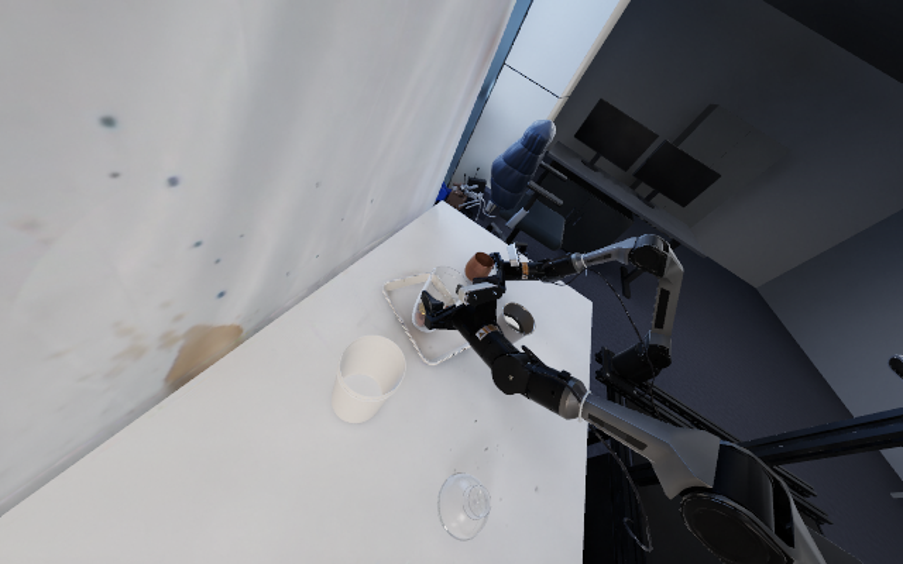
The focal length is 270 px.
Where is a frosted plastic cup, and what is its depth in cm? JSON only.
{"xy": [361, 371], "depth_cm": 52.6}
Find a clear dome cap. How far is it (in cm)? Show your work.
Pixel: (450, 506)
Opposite edges: (443, 525), (483, 485)
Apparent size = √((483 - 443)² + (525 - 485)²) = 57 px
True size ≈ 8.6 cm
Distance = focal length · true size / apparent size = 270 · 8.6 / 57 = 40.7 cm
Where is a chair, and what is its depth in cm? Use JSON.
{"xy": [510, 165], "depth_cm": 172.8}
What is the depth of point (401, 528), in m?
0.413
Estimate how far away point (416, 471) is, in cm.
46.8
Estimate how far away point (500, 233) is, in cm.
238.6
